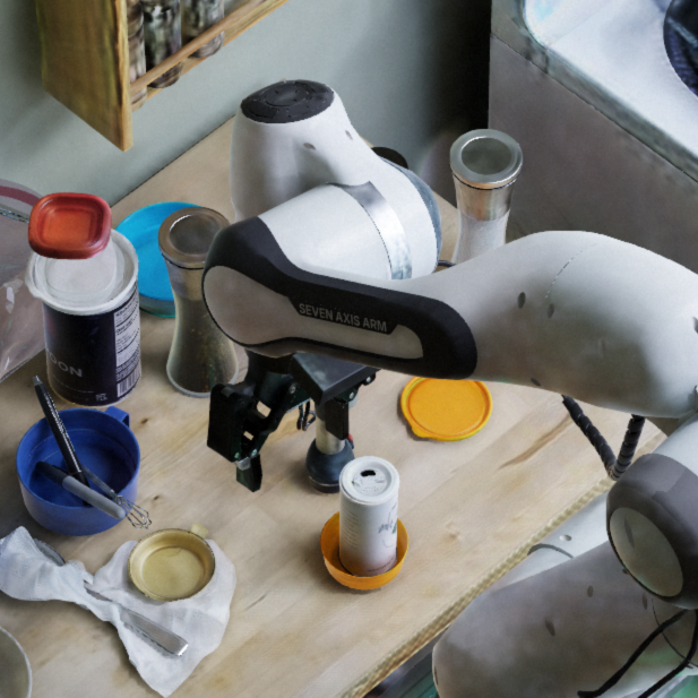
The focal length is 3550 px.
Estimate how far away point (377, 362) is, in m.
2.426
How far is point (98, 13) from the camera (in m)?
2.963
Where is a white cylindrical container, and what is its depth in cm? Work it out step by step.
Location: (359, 530)
Opposite edges: (339, 515), (396, 517)
Size in pixels = √((396 - 339)² + (517 - 515)²) = 57 px
True size ≈ 4.8 cm
Distance = focal length × true size / size in pixels = 3550 × 4.8 / 57 = 298.9 cm
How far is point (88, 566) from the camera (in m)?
3.028
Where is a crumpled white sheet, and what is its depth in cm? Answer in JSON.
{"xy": [11, 572], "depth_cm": 299.9}
